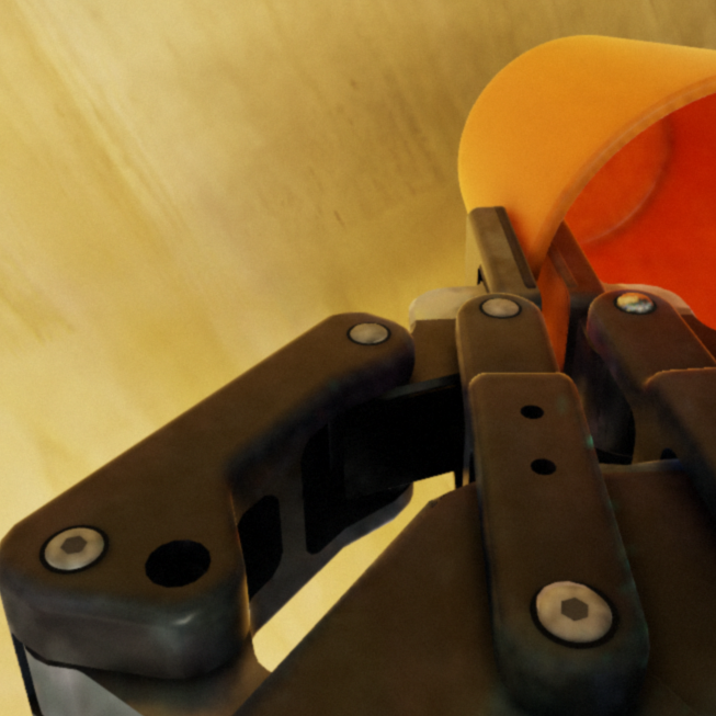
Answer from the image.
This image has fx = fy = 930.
Range to pixel (412, 291)?
(A) 828 mm (B) 329 mm (C) 522 mm (D) 1315 mm

B

Need depth of pixel (172, 469) from the camera.
(A) 98 mm (B) 38 mm (C) 61 mm

A

How far is pixel (309, 97) from where the picture was taken?
(A) 287 mm (B) 195 mm (C) 423 mm

A

Is pixel (218, 220) nearer to the camera than pixel (217, 442), or the other way round?
(A) pixel (217, 442) (B) pixel (218, 220)

A

